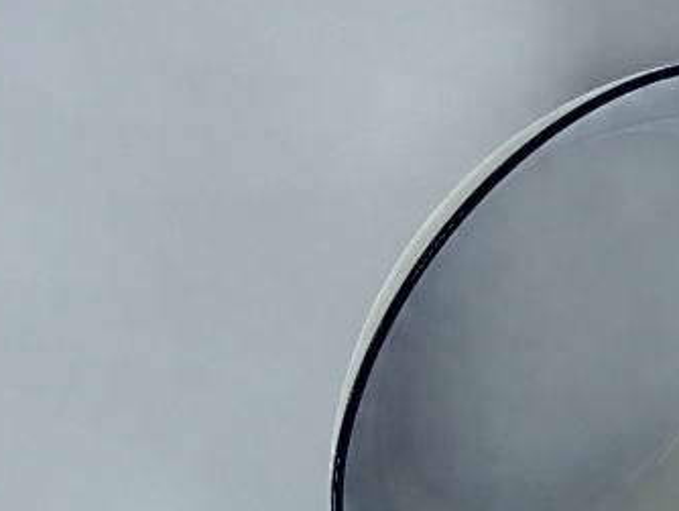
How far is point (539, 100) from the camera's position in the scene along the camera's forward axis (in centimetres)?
32.5

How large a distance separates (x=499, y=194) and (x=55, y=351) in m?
0.349

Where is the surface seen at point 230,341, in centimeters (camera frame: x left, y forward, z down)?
(5.0, 47.7, 3.8)

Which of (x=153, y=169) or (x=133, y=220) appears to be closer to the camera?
(x=153, y=169)

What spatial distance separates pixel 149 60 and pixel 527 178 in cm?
17.6

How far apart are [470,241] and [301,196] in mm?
143

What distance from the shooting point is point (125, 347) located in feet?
1.694

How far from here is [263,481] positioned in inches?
21.44

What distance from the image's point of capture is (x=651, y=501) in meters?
0.344

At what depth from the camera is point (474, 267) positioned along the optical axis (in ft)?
0.881

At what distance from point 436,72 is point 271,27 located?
0.059 m

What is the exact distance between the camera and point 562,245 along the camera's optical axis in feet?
0.924

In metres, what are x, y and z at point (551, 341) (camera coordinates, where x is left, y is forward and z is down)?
(-0.059, 0.297, 0.023)

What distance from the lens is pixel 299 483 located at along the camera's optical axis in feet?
1.743

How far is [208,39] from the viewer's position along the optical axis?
36.3 centimetres

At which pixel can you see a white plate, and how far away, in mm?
(556, 434), 318 mm
